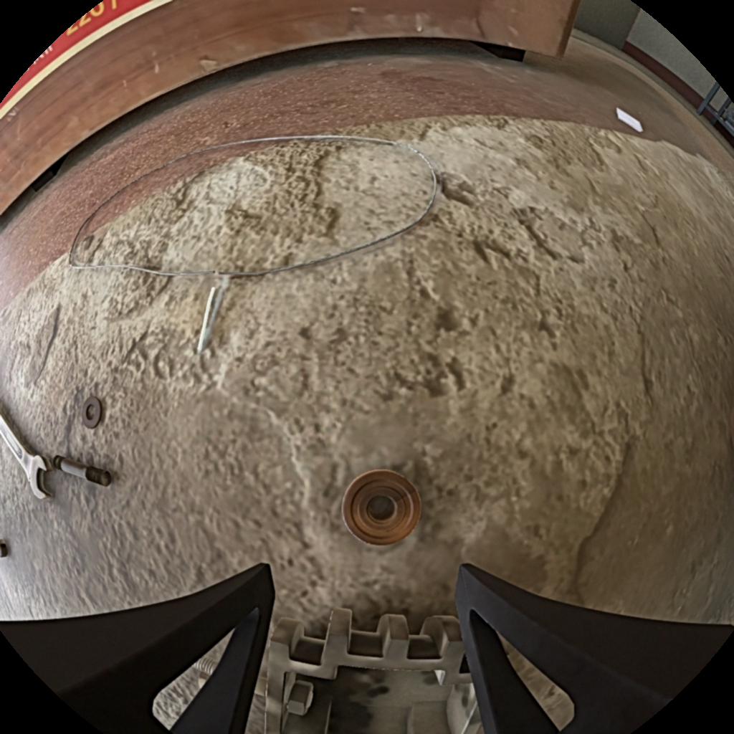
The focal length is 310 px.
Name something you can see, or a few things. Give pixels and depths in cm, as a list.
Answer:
- silver combination wrench [34,474]: 13.2 cm
- brown round spacer [391,519]: 11.9 cm
- stud bolt [68,464]: 13.5 cm

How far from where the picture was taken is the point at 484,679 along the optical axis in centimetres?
4.4

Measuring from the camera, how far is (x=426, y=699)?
3.71 inches

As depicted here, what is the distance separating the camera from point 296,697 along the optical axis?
7.6 centimetres

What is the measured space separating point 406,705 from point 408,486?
13.3cm

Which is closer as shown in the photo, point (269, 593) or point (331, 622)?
point (269, 593)

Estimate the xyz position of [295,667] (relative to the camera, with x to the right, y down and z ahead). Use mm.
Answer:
(-28, 118, 79)

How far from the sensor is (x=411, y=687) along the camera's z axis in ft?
0.320

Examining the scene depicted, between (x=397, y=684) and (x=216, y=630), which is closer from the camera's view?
(x=216, y=630)

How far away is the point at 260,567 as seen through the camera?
7.0 cm

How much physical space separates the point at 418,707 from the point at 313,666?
0.261ft

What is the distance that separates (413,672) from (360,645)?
0.166ft

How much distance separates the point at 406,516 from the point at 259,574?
71 millimetres

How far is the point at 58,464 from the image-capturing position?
5.29 inches

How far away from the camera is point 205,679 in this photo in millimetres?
98

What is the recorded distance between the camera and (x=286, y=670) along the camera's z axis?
7.9 cm

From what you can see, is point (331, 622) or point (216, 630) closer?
point (216, 630)

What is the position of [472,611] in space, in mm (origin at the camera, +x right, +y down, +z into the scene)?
(28, 64, 61)
